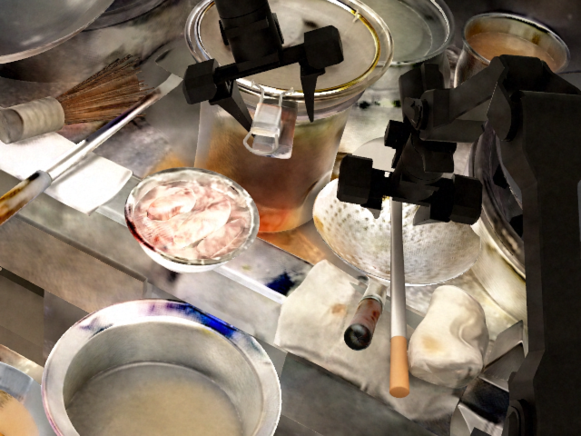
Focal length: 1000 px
Q: Tell me the distance between the camera and the wok brush @ column 83, row 98.
A: approximately 1.42 meters
Q: Tell me the distance between the camera and the steel ladle @ column 400, row 345.
A: approximately 1.18 meters
Q: Tell me the distance between the camera and the point at column 14, row 23.
A: approximately 1.47 meters
Q: Tell me the distance between the camera and the white cloth towel @ column 439, row 343.
A: approximately 1.15 meters
Q: Tell me the distance between the camera and the point at column 169, row 236.
A: approximately 1.22 meters
